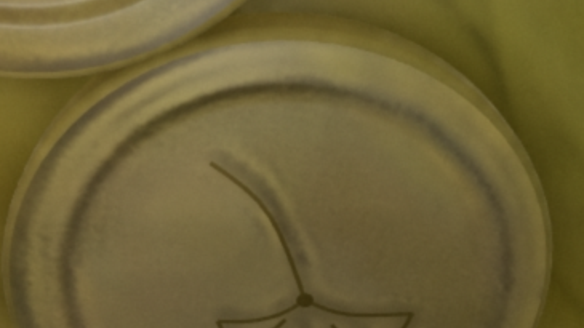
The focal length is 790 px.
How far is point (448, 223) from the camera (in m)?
0.111
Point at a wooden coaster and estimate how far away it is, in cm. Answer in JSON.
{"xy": [316, 258], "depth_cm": 11.3}
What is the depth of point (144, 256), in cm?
11.3
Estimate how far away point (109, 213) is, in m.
0.110
